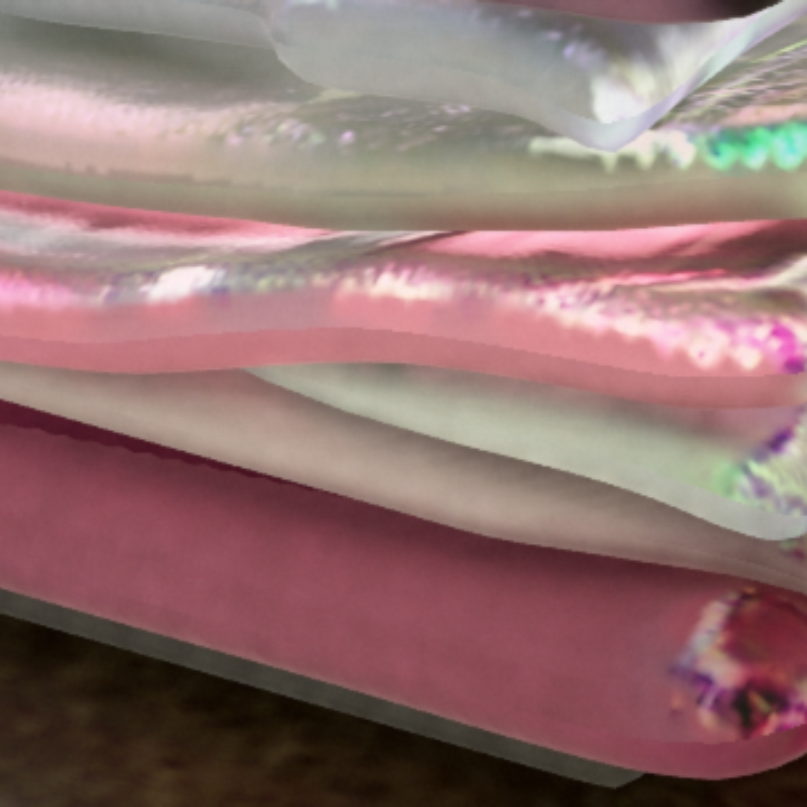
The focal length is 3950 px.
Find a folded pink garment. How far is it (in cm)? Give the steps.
Position in the image: (270, 548)
Opposite edges: (119, 623), (155, 455)
Span in pixels = sqrt((155 - 119)^2 + (623 - 455)^2) = 172 px
Physical span: about 1.9 cm
Depth = focal length * physical span / span in pixels = 3950 * 1.9 / 172 = 43.6 cm
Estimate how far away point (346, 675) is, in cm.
41.3
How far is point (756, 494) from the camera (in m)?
0.38
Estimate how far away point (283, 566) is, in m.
0.41
